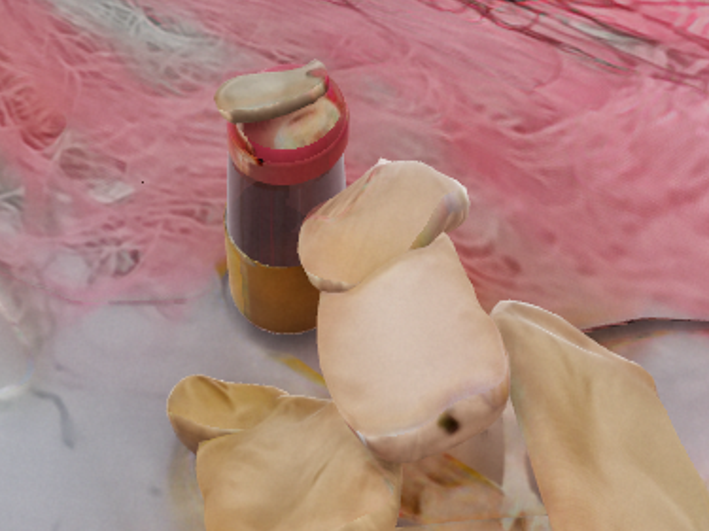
How far away from the viewer does the surface at <176, 494> sit in m? Return JSON.
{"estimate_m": 1.43}

Does the gap between the lens and the surface at <611, 358> exceed 0.9m? Return JSON.
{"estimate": true}

What's the range from the camera to the surface at <660, 55> in m? Return JSON.
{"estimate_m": 1.54}

How far back from the lens is the surface at <647, 477> in m? Return JSON.
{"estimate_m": 1.34}

Work out how far the surface at <178, 174> is from the surface at <660, 55>. Report lengths in m. Return JSON.
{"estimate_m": 0.30}

Looking at this photo, what's the depth of the surface at <19, 429> in m? Return JSON.
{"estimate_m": 1.46}

